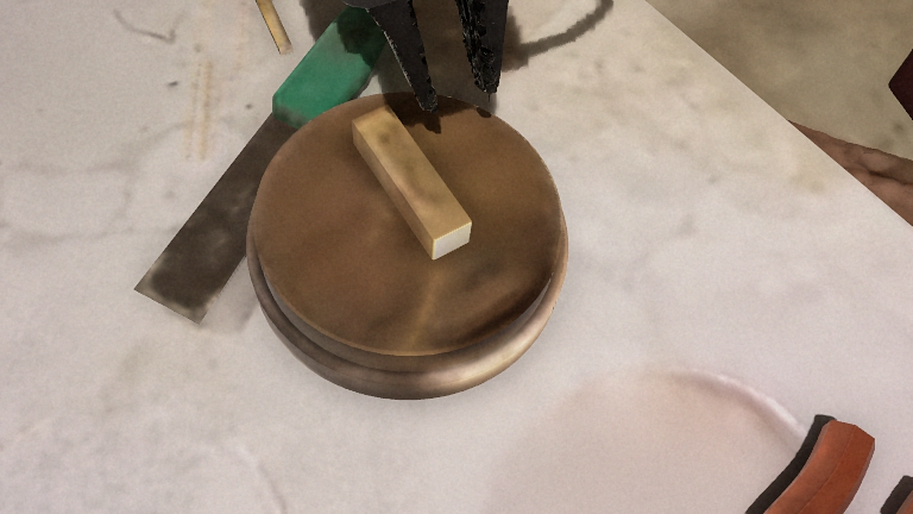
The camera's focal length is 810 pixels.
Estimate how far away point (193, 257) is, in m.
0.303
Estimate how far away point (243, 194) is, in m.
0.317
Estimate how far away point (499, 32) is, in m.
0.239
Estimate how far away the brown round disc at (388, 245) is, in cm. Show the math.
Real span ~ 10.9 cm
Opposite edges: (246, 245), (567, 245)
Span in pixels = 567 - 246 = 321 px
Distance = focal length * real span / span in pixels = 810 * 10.9 / 321 = 27.5 cm
